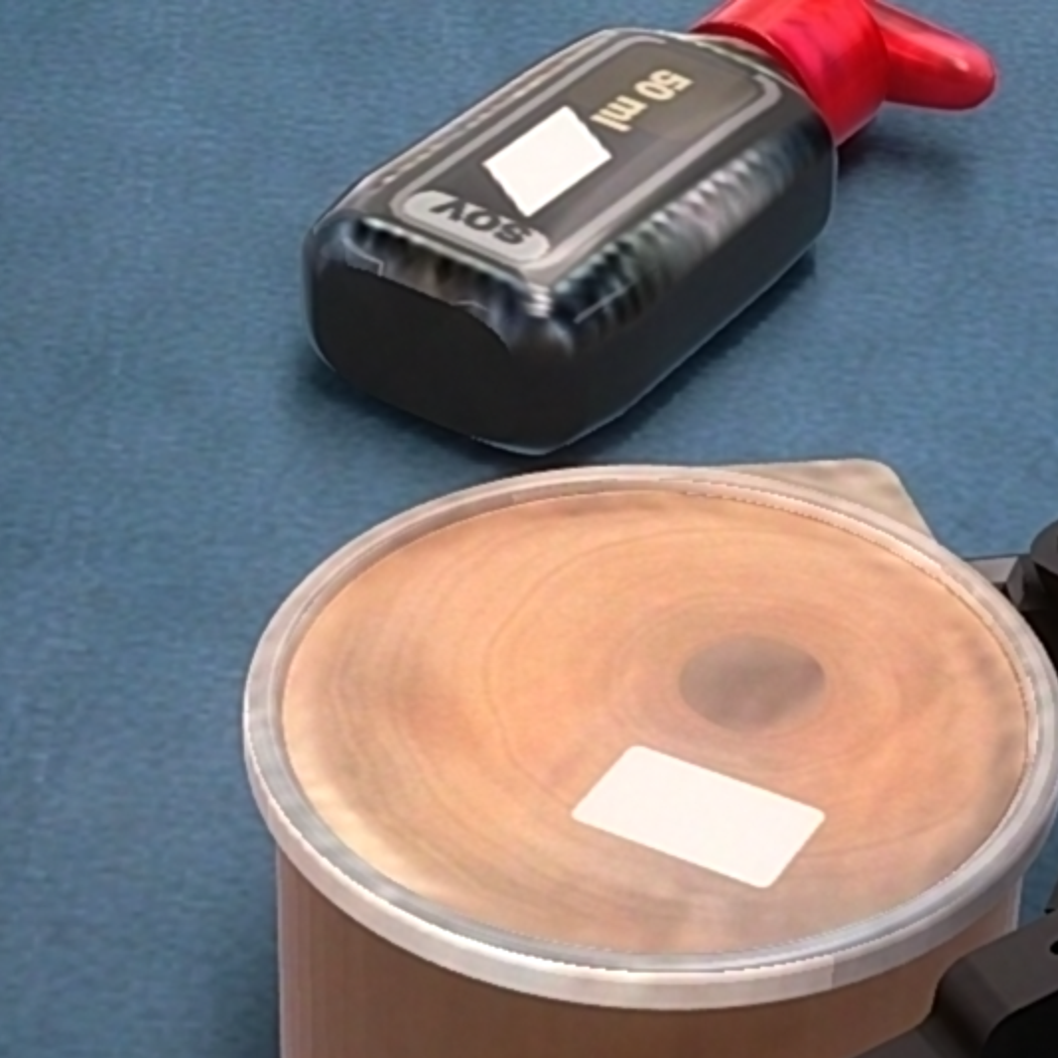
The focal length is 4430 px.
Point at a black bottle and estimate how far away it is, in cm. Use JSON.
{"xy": [548, 243], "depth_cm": 58.4}
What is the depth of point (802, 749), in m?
0.454
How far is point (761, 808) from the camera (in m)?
0.447
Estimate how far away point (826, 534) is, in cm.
48.4
